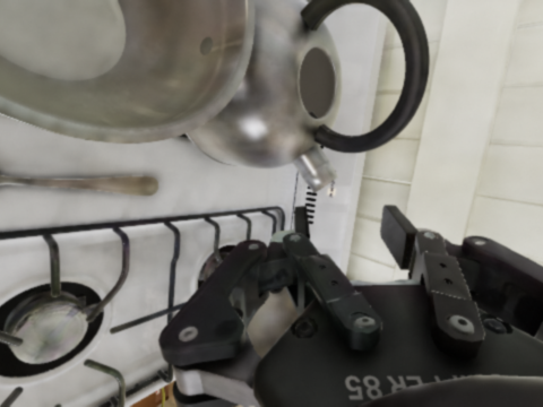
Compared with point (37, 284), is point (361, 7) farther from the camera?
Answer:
yep
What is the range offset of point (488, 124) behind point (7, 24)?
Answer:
Looks like 18.8 centimetres.
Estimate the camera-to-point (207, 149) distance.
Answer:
Close to 32.5 centimetres.
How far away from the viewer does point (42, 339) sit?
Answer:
Around 29.9 centimetres.
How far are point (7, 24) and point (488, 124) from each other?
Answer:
Looks like 54.9 centimetres.
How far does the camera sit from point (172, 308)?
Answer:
Roughly 36.0 centimetres.
